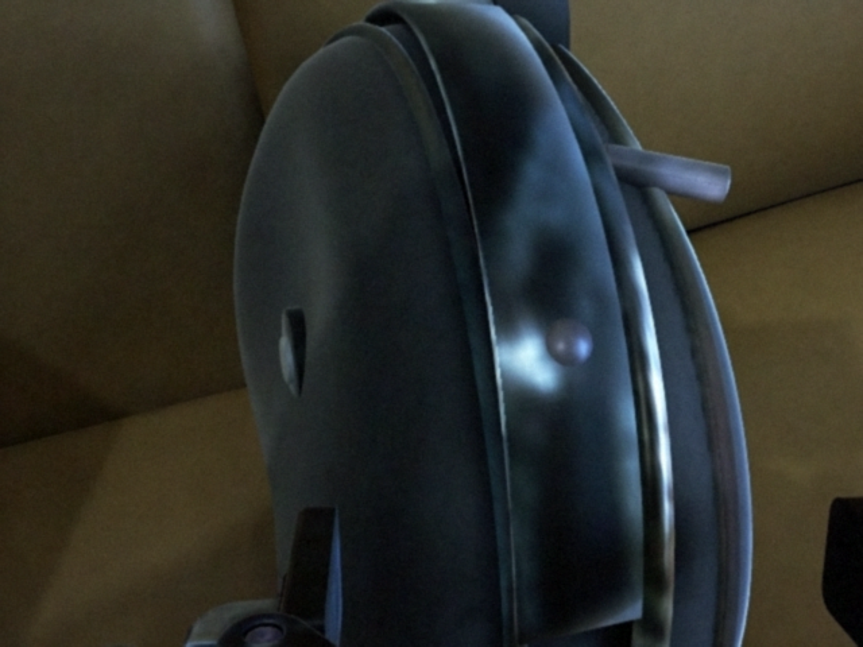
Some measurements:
Ignoring sideways offset, point (325, 139) is ahead of the fingertips along the gripper's pointing direction by 5 centimeters.
As shown by the wrist cam, the gripper reaches point (325, 139) in aim by moving up.
Point (50, 136) is located 22 centimeters from the end effector's fingertips.
